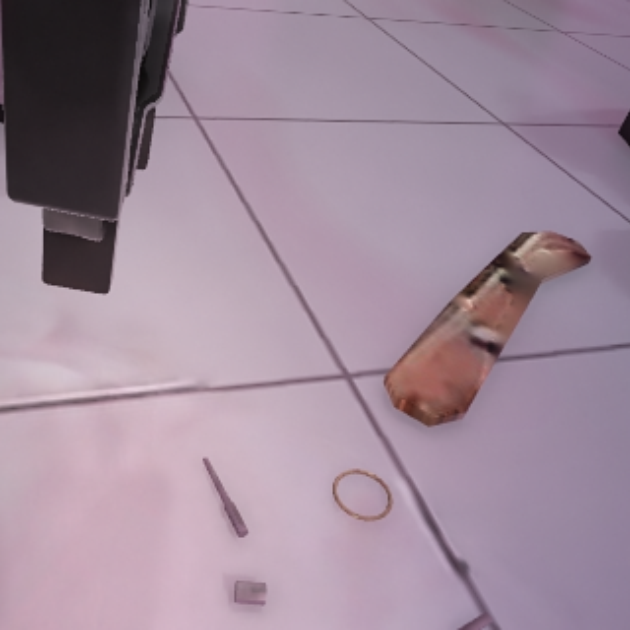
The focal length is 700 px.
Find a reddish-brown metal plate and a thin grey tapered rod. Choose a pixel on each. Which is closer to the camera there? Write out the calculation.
Reddish-brown metal plate: at (430, 386), depth ≈ 34.3 cm
Thin grey tapered rod: at (231, 510), depth ≈ 27.5 cm
Compare the depths: 27.5 < 34.3
Closer: thin grey tapered rod
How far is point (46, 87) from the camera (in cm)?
14.7
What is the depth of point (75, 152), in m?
0.158
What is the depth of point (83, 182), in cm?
16.3
